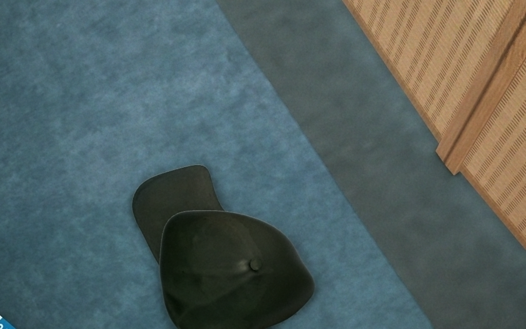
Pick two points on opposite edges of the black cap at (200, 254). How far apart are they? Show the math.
Real size ≈ 17.3 cm
Edge pixels: (159, 269), (277, 228)
Size in the image = √((277 - 159)² + (269 - 228)²) = 125 px
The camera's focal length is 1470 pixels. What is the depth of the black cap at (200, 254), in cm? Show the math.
Distance = focal length × real size / size in the image = 1470 × 17.3 / 125 = 203.4 cm
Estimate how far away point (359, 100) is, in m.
2.884
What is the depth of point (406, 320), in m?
2.044
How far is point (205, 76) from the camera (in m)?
2.126
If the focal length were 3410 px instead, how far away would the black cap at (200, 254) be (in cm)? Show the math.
Distance = focal length × real size / size in the image = 3410 × 17.3 / 125 = 471.9 cm
